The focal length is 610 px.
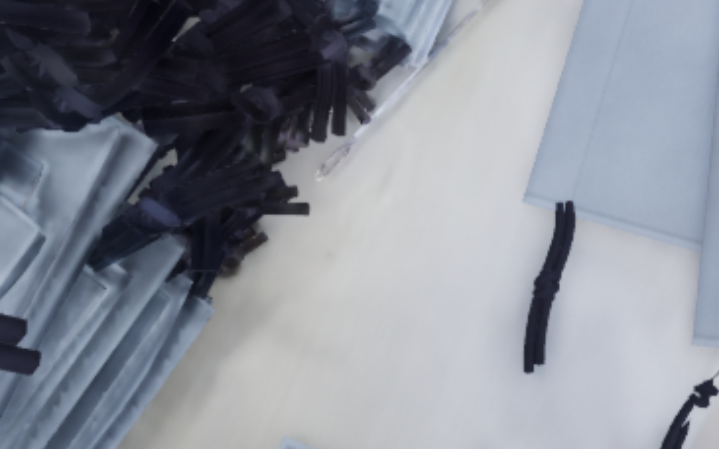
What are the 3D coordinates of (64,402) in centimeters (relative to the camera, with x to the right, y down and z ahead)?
(-7.5, 5.0, 18.5)

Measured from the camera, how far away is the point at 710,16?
20.9 centimetres

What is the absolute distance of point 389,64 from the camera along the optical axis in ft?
0.775

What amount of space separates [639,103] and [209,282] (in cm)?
16.0

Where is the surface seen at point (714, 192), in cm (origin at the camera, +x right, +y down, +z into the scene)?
(12.5, -1.2, 19.4)

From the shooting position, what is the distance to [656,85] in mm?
210

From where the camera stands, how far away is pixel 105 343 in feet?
0.608

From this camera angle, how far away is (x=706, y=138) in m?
0.201

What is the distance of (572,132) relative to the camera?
217 millimetres

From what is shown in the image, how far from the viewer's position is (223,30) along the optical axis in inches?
6.71

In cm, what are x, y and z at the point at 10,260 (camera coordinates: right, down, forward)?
(-7.1, 1.0, 15.4)

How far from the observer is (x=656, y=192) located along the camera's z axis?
8.00 inches

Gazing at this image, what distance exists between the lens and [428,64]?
0.792 feet
